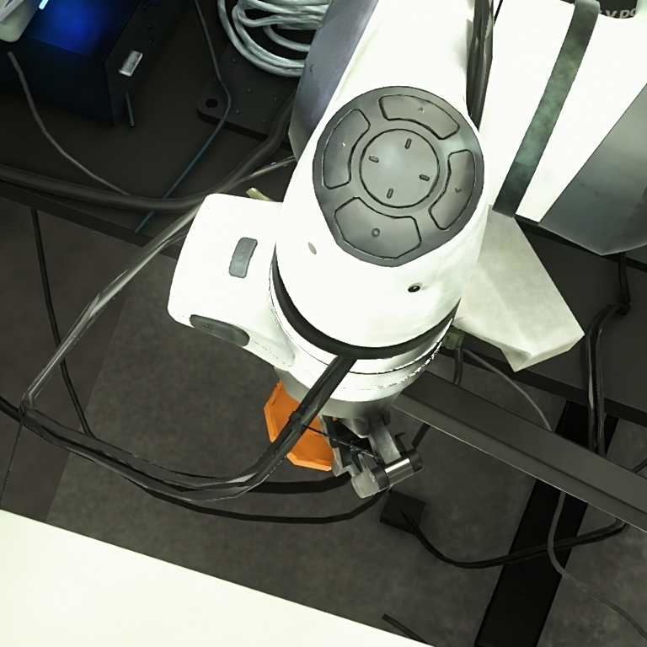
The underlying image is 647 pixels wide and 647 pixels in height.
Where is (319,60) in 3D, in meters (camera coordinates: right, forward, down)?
(-0.002, 0.757, -0.114)

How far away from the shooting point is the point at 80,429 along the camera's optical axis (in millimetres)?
2224

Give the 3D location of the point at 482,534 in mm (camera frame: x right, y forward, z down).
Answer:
(196, 2158, 260)

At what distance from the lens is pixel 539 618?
1997 mm

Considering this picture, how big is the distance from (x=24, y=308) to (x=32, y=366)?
8.7 centimetres

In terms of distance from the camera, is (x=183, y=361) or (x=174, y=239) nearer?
(x=174, y=239)

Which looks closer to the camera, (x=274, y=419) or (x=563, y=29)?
(x=563, y=29)

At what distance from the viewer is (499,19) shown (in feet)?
2.458

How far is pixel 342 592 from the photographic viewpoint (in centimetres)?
211.9

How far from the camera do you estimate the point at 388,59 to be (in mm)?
722

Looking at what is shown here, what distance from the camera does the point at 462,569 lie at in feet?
7.007

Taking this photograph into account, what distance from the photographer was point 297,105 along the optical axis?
760 millimetres

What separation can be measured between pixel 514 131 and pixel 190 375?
5.071ft

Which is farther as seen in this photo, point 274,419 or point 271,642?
point 271,642

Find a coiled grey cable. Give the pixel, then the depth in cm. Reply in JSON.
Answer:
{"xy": [291, 17], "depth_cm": 155.9}

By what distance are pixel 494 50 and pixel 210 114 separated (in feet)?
2.678

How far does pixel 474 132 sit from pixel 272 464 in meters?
0.182

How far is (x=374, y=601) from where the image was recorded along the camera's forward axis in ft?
6.936
